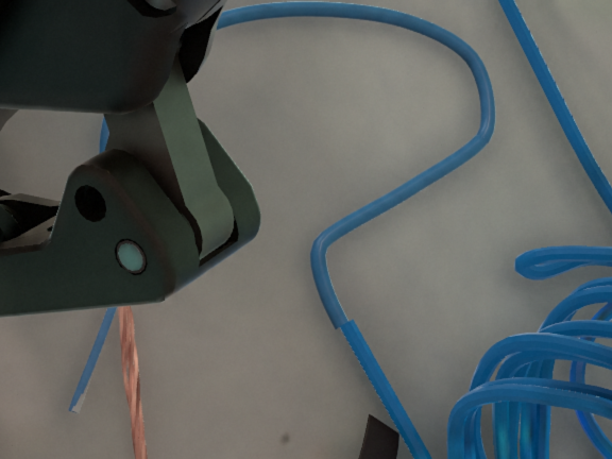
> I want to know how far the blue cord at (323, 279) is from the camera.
approx. 39.7 cm
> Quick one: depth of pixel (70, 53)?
approx. 24.9 cm
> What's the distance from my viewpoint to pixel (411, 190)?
approx. 41.4 cm
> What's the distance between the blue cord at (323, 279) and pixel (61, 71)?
approx. 15.6 cm
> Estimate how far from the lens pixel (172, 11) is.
approx. 24.0 cm
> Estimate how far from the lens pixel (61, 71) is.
approx. 25.1 cm
